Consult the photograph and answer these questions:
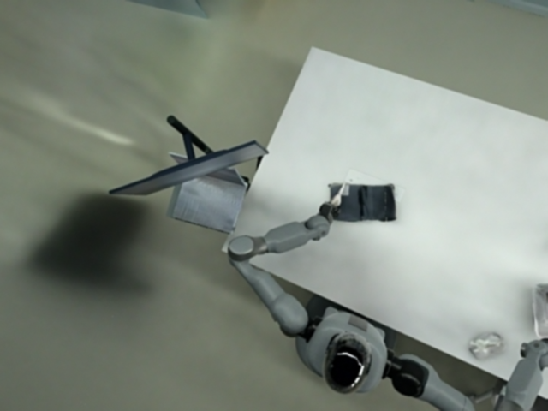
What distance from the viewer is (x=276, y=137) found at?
7.485 ft

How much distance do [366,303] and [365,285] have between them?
8.4cm

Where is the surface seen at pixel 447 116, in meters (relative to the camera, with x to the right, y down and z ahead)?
(0.855, -0.441, 2.137)

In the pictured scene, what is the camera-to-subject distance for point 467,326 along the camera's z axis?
1.969 m

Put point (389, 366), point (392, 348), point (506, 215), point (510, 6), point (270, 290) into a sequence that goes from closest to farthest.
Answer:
point (389, 366) → point (270, 290) → point (506, 215) → point (392, 348) → point (510, 6)

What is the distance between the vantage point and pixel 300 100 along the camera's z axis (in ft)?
7.510

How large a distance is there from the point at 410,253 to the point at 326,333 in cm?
76.5

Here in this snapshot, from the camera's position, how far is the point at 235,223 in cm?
210.9

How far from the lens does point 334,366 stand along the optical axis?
3.975 ft

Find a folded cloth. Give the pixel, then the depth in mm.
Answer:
(367, 202), 2124 mm

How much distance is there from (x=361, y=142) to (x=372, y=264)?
611mm

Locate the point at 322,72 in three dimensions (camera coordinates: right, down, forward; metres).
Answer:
(0.256, -0.704, 2.292)

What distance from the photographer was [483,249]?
6.591ft

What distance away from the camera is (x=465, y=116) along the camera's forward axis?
2121 mm

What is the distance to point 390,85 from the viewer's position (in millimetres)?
2214

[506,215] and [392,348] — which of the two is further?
[392,348]

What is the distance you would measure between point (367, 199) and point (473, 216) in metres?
0.495

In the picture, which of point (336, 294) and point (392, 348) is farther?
point (392, 348)
